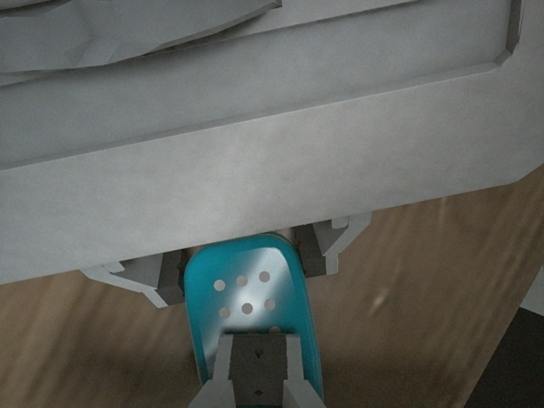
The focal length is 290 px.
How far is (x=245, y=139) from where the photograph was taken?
0.065 metres

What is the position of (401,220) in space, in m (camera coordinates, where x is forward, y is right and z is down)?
(0.142, 0.063, 0.008)

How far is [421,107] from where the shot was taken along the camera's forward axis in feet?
0.213

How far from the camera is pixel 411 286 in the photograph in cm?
14.2

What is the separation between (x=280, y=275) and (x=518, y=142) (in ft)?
0.279

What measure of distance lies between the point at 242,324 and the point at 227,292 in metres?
0.014

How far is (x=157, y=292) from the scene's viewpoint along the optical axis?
0.118m

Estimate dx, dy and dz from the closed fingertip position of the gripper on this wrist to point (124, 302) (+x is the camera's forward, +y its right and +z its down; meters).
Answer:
(0.029, -0.067, -0.004)

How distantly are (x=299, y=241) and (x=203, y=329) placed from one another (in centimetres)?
5.2

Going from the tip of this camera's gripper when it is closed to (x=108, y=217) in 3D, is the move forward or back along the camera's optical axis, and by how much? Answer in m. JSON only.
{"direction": "back", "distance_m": 0.039}

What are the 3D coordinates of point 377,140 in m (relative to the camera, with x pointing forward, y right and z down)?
(0.069, 0.025, -0.015)

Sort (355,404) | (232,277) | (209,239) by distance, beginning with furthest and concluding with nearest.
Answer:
1. (355,404)
2. (232,277)
3. (209,239)

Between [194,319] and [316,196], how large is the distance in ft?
0.242

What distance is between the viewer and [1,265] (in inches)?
3.21

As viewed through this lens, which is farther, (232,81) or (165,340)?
(165,340)

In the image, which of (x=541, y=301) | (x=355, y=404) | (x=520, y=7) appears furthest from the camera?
(x=541, y=301)

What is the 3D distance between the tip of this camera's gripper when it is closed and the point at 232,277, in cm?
2.6

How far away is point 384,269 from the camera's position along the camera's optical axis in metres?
0.142

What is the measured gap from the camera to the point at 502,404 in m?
0.294

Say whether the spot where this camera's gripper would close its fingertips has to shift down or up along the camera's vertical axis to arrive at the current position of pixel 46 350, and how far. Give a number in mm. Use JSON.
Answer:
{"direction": "down", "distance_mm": 19}

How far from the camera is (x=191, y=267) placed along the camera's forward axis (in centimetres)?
11.7

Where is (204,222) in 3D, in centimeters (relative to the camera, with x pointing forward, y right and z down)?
(8.0, -1.8, 0.5)

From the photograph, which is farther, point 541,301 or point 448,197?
point 541,301

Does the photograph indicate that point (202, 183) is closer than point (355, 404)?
Yes

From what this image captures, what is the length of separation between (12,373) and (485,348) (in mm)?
228

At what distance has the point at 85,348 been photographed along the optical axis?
14.3 cm

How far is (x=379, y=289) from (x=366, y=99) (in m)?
0.107
